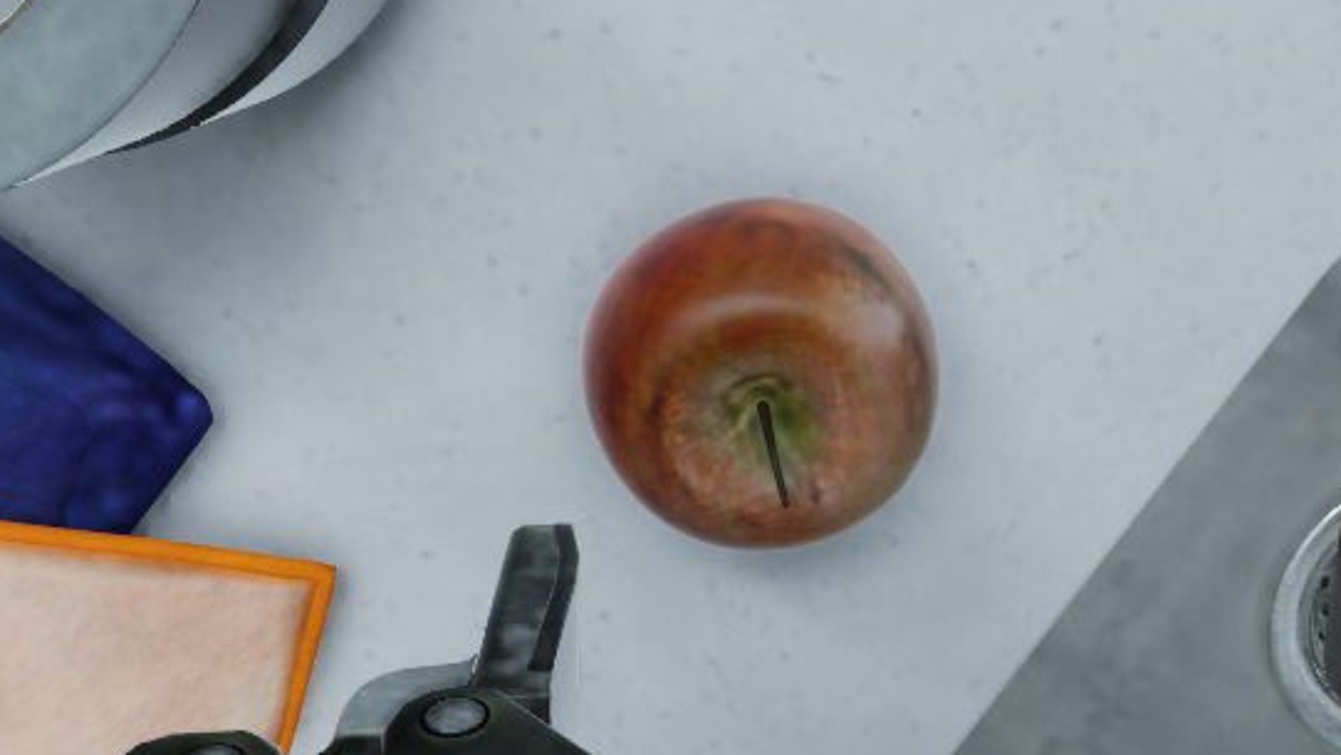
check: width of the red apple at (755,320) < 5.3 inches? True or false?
true
